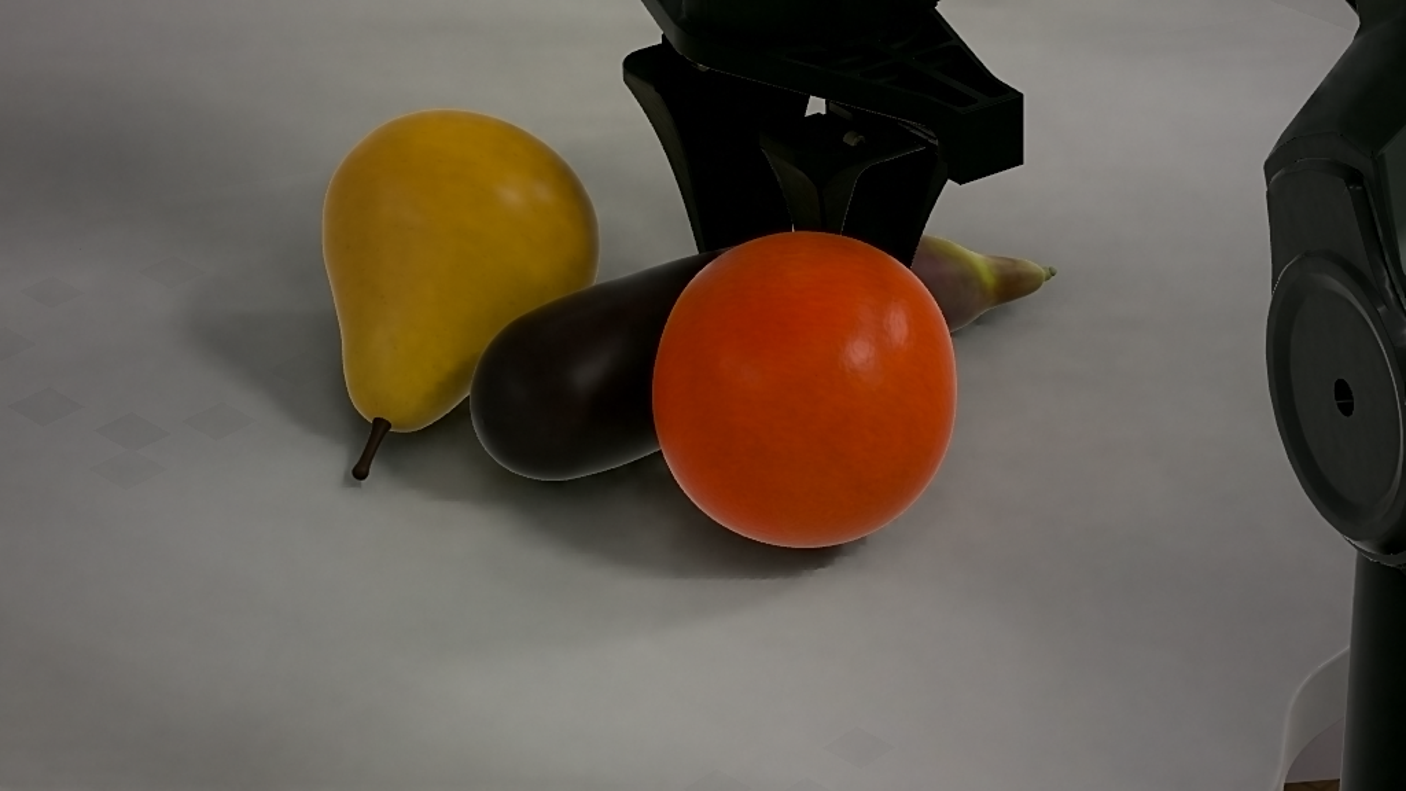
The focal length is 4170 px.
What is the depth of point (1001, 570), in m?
1.03
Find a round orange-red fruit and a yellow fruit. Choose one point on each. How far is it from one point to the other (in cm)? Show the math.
Round orange-red fruit: pixel (820, 350), depth: about 99.8 cm
Yellow fruit: pixel (514, 217), depth: about 107.4 cm
Difference across the image: about 8.4 cm
Depth difference = 107.4 - 99.8 = 7.6 cm
Distance = sqrt(difference across the image^2 + depth difference^2) = sqrt(8.4^2 + 7.6^2) = 11.3 cm
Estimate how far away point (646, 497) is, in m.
1.06
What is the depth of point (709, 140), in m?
1.10
